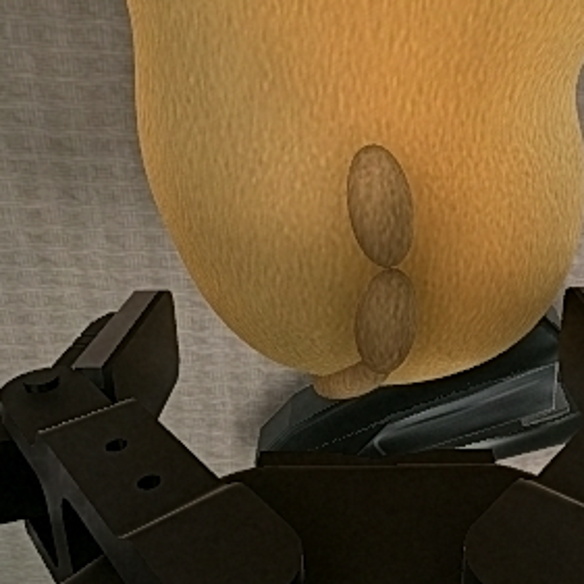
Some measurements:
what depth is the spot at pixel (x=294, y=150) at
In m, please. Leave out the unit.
0.114

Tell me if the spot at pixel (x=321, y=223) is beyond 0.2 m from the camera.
No

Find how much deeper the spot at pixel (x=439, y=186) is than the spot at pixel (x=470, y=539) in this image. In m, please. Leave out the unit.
0.054

